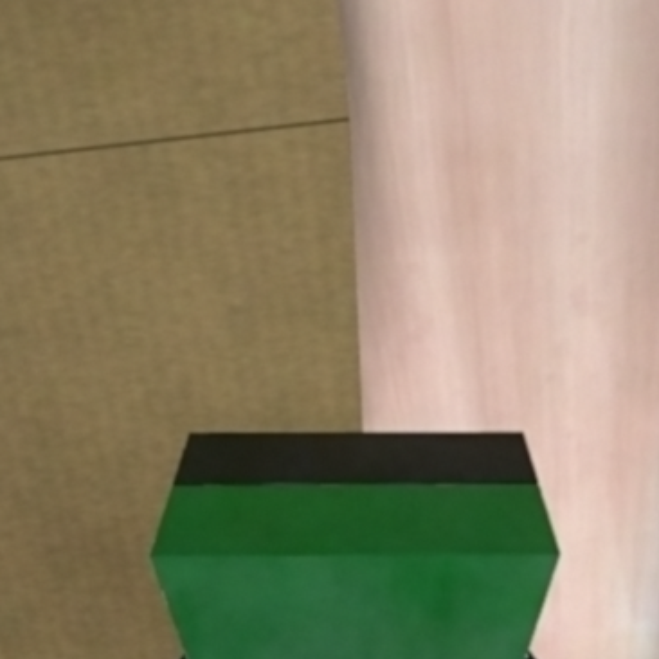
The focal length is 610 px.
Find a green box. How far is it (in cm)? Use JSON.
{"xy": [306, 559], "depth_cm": 6.2}
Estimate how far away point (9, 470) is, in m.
0.164
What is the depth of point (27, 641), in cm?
17.6
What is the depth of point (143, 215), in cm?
14.8
